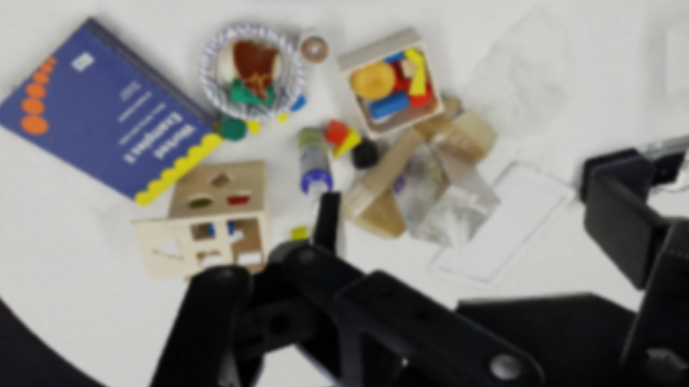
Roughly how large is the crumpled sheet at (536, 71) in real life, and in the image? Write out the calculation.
Real span ≈ 18.4 cm
Edges: (485, 115), (567, 46)
Span in pixels = √((567 − 485)² + (115 − 46)²) = 107 px
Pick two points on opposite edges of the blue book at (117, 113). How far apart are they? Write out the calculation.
Real span ≈ 19.3 cm
Edges: (74, 167), (155, 68)
Span in pixels = √((155 − 74)² + (167 − 68)²) = 128 px
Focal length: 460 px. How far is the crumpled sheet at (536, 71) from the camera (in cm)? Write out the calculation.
Depth = focal length × real span / span in pixels = 460 × 18.4 / 107 = 79.1 cm
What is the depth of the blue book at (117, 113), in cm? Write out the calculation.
Depth = focal length × real span / span in pixels = 460 × 19.3 / 128 = 69.4 cm
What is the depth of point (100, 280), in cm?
88.5
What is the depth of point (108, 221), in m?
0.82
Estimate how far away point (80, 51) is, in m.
0.61
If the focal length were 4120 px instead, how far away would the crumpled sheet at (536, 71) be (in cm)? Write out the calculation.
Depth = focal length × real span / span in pixels = 4120 × 18.4 / 107 = 708.5 cm
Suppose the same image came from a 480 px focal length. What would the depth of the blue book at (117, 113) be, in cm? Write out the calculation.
Depth = focal length × real span / span in pixels = 480 × 19.3 / 128 = 72.4 cm
